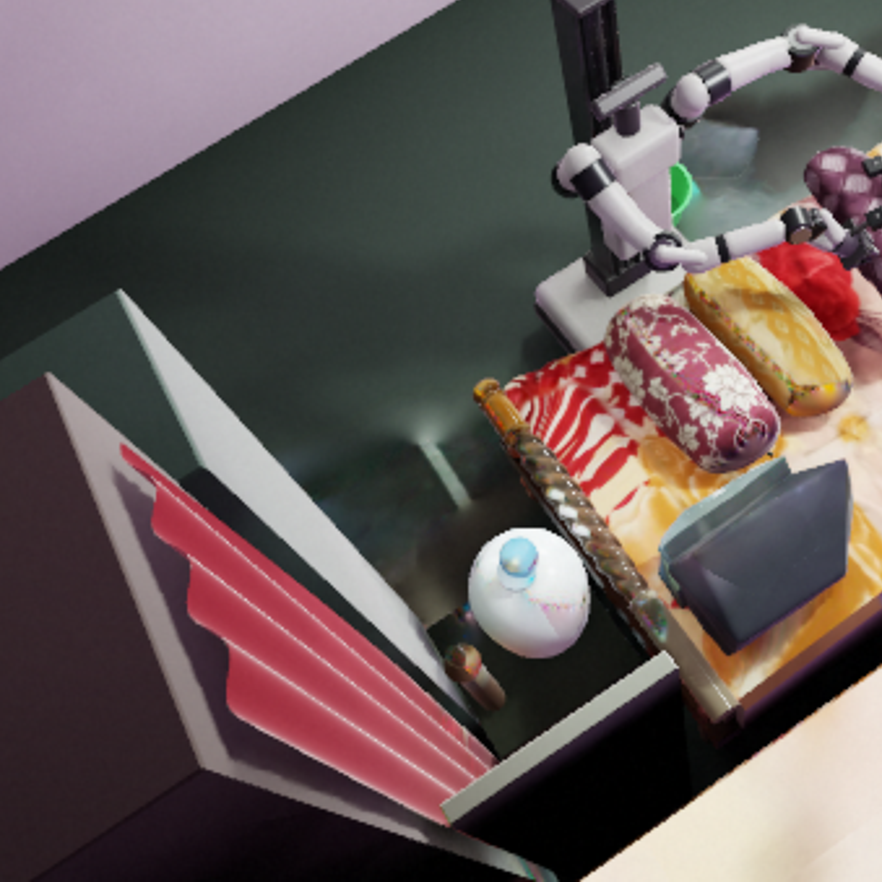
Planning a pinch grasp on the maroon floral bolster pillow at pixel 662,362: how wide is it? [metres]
0.24
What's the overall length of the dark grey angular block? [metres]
0.43
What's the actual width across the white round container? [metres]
0.26
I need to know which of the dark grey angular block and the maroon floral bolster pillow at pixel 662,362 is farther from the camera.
maroon floral bolster pillow
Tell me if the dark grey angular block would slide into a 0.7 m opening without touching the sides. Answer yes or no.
yes
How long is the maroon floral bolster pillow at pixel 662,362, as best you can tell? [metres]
0.48
